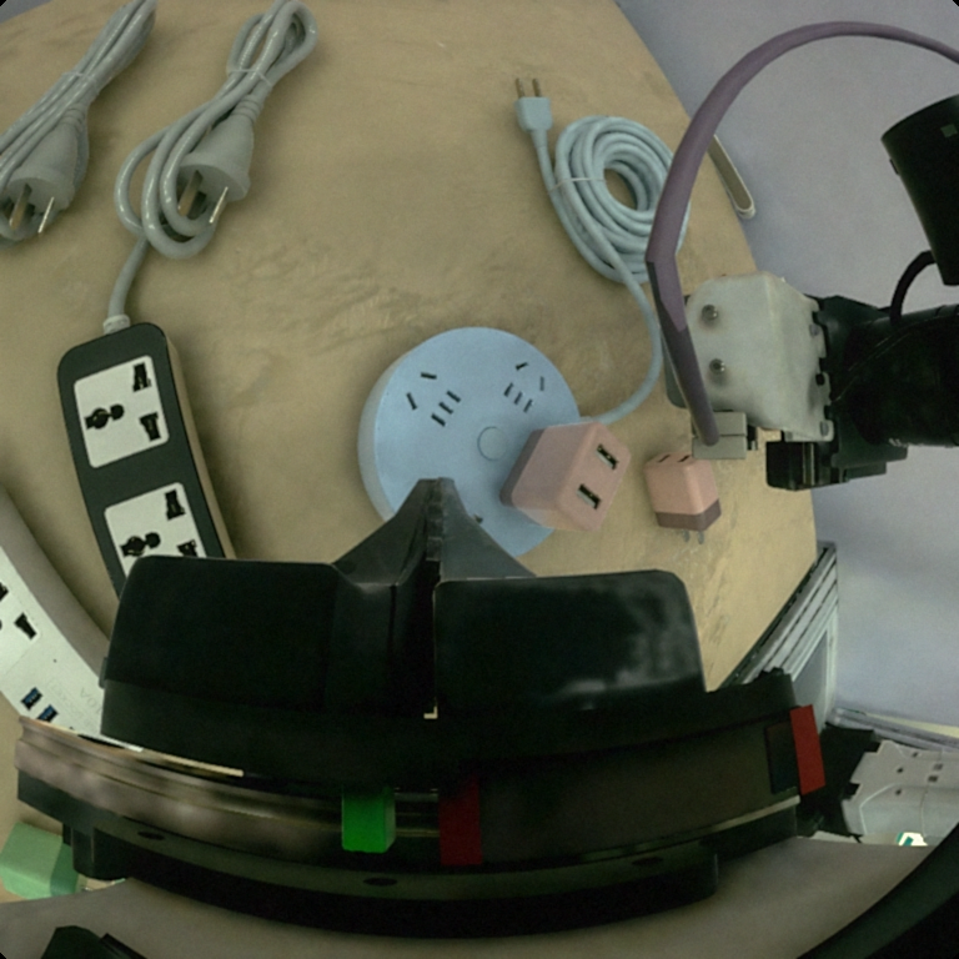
Euclidean distance to the black power strip at column 136, row 425 from fingertips (cm): 11.3
the pink plug at column 565, row 480 depth estimate (cm): 17.1
the point at column 387, row 501 horizontal side vs hand: left
